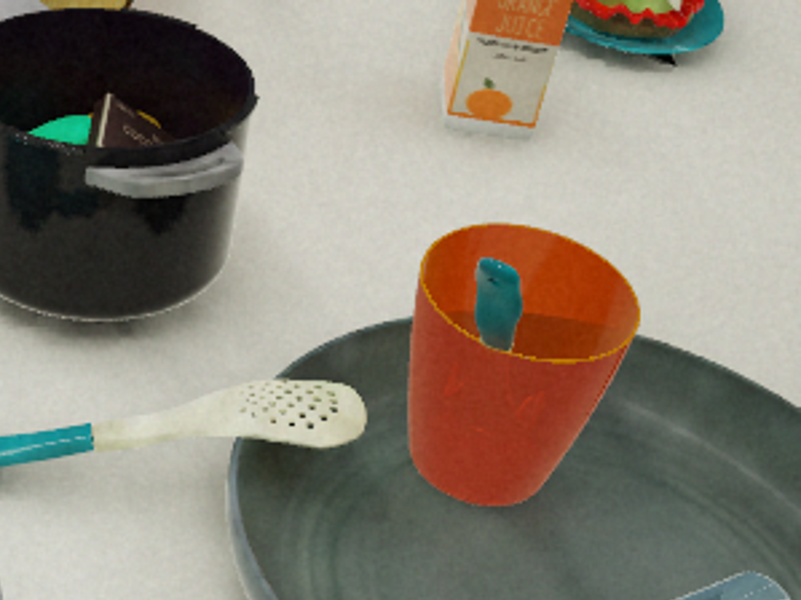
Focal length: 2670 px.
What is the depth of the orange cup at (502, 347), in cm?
95.0
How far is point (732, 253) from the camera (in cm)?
112.6
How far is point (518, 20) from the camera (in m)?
1.134
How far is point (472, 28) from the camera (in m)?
1.138
